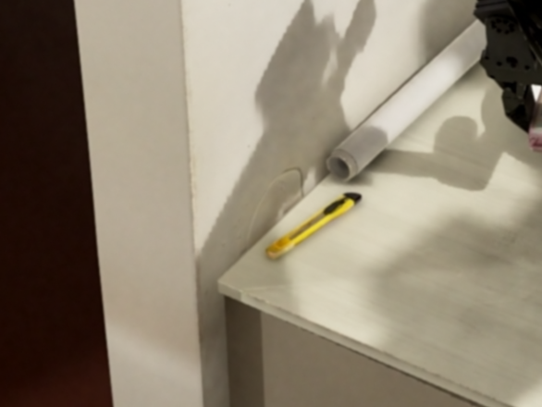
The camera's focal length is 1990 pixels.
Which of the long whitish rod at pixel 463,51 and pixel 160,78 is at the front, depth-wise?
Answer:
pixel 160,78
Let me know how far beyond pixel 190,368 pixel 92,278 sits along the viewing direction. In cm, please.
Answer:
155 cm
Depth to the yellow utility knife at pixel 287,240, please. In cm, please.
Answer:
203 cm
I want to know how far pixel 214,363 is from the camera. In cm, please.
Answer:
206 cm
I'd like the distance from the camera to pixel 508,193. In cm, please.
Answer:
208 cm
